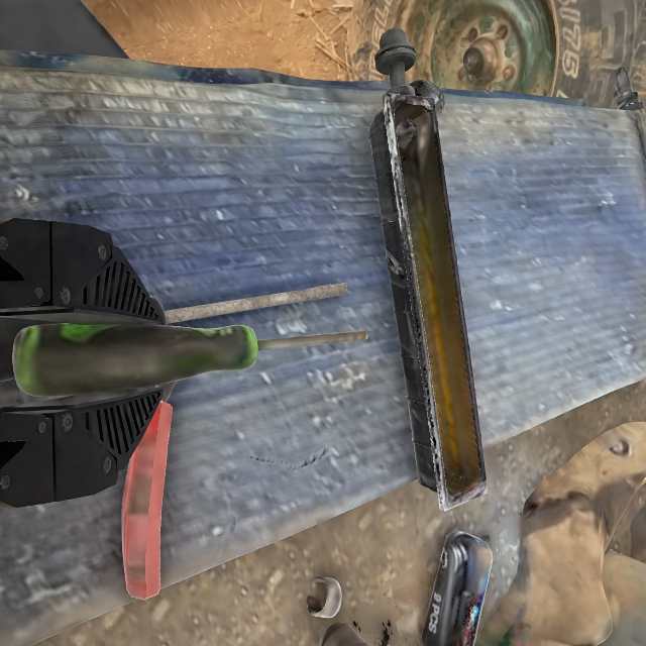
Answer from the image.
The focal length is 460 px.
Operator: Give the depth of the spot at <239, 389> relative to the camera. Tell me briefly.
Robot: It's 29.3 centimetres away.
Operator: Which of these is closer to the viewer: the spot at <626, 485> or the silver ring at <330, 612>? Tell me briefly.
Robot: The silver ring at <330, 612>.
Operator: The spot at <47, 133> and the spot at <459, 438>: which of them is farther from the lens? Tell me briefly.
Robot: The spot at <459, 438> is further away.
Operator: For my depth test, please say which of the spot at <356, 644> and the spot at <30, 136> is the farther object. Tell me briefly.
Robot: The spot at <356, 644> is the farther one.
Operator: What depth does the camera see the long narrow channel at <426, 256> at? Tell me briefly.
Robot: I'd say 33.9 centimetres.
Operator: Can you tell how far the spot at <184, 391> is from the camera? Tell me briefly.
Robot: About 27.7 centimetres.
